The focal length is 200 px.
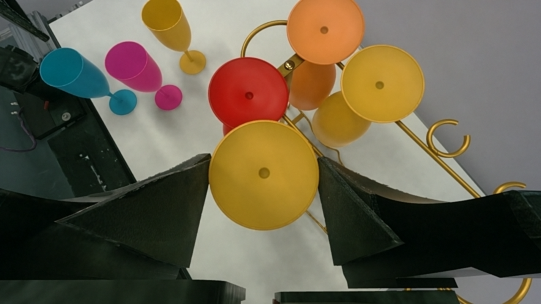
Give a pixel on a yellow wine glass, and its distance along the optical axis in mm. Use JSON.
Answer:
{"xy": [247, 180], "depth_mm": 141}

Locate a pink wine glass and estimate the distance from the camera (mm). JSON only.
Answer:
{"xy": [140, 76], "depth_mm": 393}

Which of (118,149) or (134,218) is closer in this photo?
(134,218)

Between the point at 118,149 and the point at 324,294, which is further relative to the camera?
the point at 118,149

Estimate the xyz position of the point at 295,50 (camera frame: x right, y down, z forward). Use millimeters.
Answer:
(24, -100, 199)

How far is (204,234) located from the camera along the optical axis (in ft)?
1.613

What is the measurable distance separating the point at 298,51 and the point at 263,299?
515mm

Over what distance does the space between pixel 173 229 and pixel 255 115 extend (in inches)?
4.88

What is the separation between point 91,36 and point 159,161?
43.5cm

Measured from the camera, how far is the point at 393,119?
7.25 inches

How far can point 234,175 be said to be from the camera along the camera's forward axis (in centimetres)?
14.0

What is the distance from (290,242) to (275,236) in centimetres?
3.8

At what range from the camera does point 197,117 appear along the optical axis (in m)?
0.544

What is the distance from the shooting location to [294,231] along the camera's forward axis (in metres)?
0.492

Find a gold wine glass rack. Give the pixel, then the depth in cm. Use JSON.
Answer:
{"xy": [435, 152], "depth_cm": 18.5}

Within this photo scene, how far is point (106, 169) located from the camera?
0.524m

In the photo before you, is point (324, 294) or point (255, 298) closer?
point (324, 294)

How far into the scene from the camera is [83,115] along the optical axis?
54.8 centimetres

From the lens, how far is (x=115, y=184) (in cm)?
51.7

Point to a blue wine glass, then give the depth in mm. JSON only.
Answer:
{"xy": [58, 74], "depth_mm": 420}

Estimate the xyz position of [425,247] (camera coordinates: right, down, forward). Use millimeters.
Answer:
(43, 26, 56)
